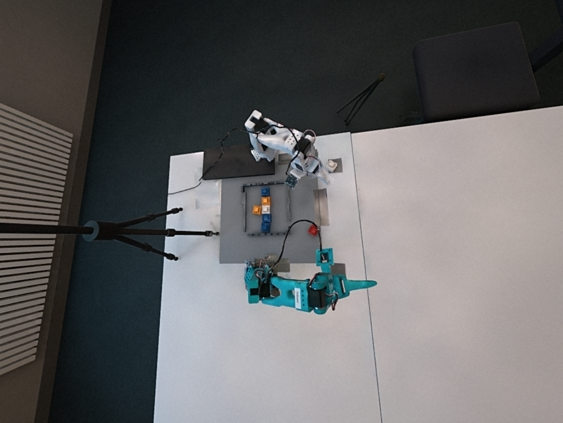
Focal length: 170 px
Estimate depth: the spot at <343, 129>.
1.430 m
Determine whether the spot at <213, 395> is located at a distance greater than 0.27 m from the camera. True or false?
true
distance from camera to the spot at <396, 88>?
1.402 m
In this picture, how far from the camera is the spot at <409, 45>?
1.436 m
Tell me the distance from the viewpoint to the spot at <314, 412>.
0.557 m
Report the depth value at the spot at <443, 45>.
0.886 m
